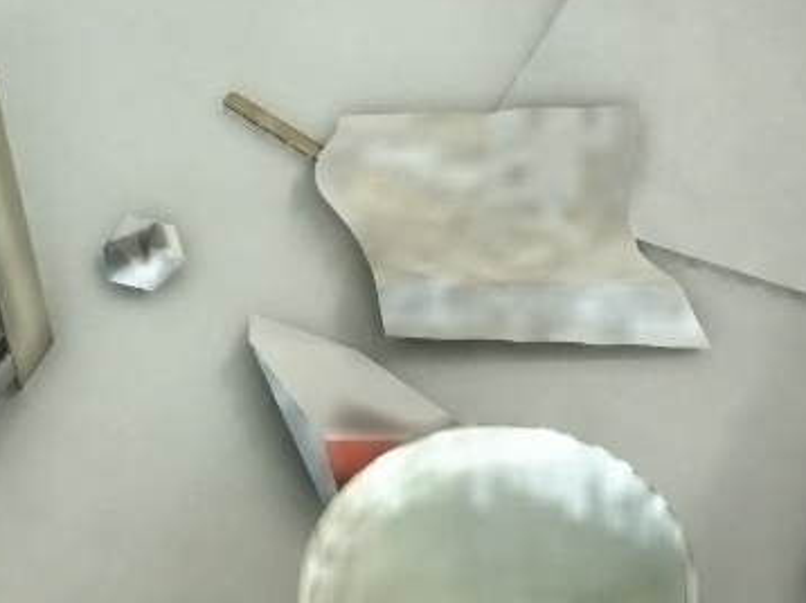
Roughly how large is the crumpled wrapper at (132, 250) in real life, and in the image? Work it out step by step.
True span ≈ 2.5 cm
Endpoints: (105, 244), (182, 263)
Apparent span = √((182 − 105)² + (263 − 244)²) = 79 px
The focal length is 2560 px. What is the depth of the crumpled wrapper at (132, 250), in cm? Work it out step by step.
Distance from the camera = focal length × true span ÷ apparent span = 2560 × 2.5 ÷ 79 = 81.0 cm
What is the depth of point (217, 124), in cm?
83.3
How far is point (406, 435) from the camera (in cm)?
72.9
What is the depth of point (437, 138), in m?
0.809
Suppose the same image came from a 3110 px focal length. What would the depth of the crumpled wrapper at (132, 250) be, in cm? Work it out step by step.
Distance from the camera = focal length × true span ÷ apparent span = 3110 × 2.5 ÷ 79 = 98.4 cm
